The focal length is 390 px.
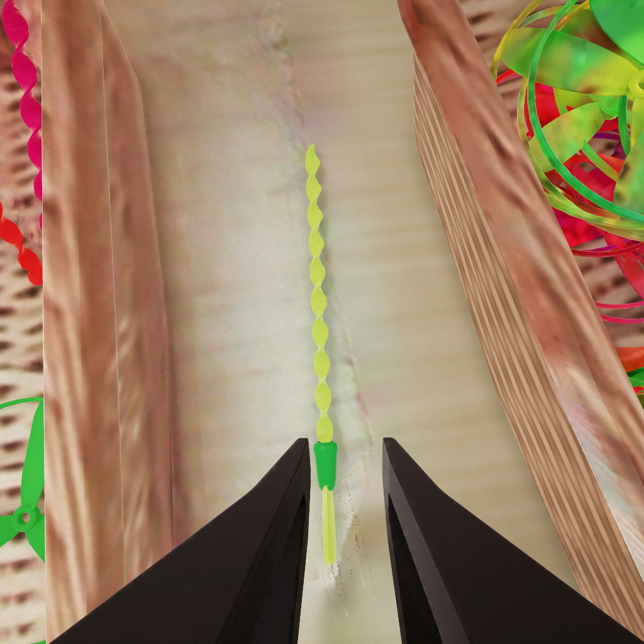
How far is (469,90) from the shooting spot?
0.157 metres

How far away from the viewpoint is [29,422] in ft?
0.729

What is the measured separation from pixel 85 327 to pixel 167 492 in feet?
0.391

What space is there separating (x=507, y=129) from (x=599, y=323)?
0.265 ft

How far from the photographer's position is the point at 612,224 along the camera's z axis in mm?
162

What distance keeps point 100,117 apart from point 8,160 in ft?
0.454

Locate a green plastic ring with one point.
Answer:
[625,208]

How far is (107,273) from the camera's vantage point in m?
0.151

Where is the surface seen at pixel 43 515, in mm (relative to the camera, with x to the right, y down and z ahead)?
(-151, 105, 213)

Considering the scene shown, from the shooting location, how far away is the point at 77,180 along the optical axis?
14.7 cm

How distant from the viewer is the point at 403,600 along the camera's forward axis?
84 millimetres

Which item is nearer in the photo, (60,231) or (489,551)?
(489,551)

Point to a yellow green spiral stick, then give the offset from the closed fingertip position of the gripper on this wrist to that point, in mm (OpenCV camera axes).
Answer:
(320, 449), offset (-8, 32, 104)

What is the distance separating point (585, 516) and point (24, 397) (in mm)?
298

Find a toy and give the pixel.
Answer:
[23, 64]

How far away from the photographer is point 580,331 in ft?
0.455

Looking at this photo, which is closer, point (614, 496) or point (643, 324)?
point (614, 496)

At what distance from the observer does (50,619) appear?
120 mm

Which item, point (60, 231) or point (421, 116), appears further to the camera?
point (421, 116)

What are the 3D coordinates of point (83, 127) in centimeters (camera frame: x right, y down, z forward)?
(-9.4, -7.6, 15.4)
